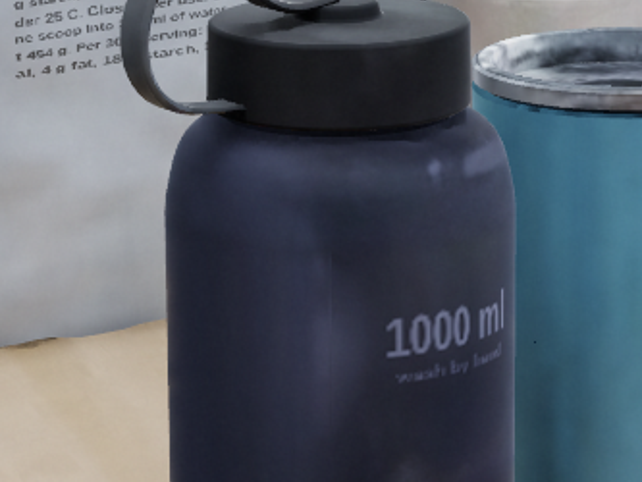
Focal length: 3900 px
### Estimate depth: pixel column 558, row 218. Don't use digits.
one thousand eighty-two millimetres

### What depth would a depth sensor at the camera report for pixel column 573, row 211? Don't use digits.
one thousand seventy-nine millimetres

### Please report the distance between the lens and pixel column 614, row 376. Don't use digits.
one thousand ninety millimetres

